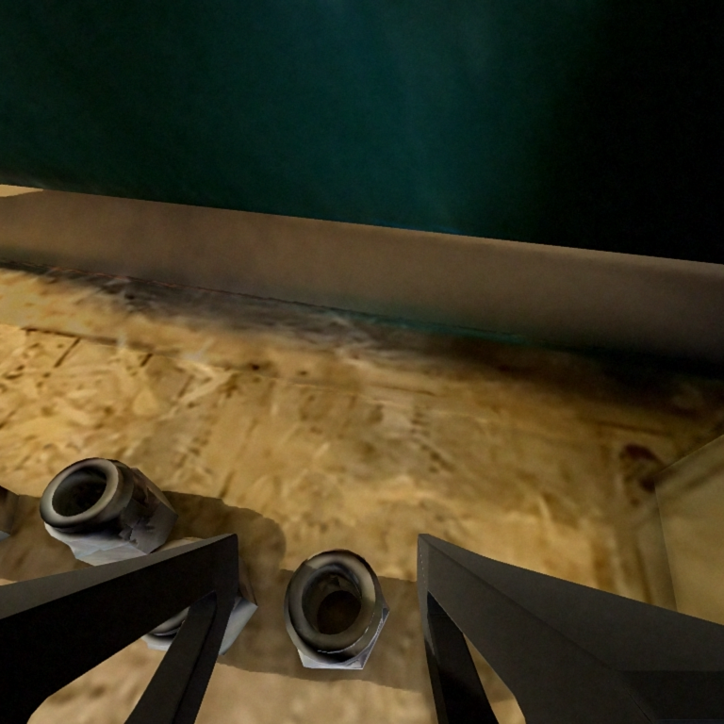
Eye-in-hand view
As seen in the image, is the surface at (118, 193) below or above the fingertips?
above
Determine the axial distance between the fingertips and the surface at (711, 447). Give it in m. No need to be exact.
0.02 m
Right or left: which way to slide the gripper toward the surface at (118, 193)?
left
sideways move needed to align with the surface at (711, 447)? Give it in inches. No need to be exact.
5 in to the right
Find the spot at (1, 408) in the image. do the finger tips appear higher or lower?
lower
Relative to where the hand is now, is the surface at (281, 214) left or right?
left
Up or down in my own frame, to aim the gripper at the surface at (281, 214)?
up
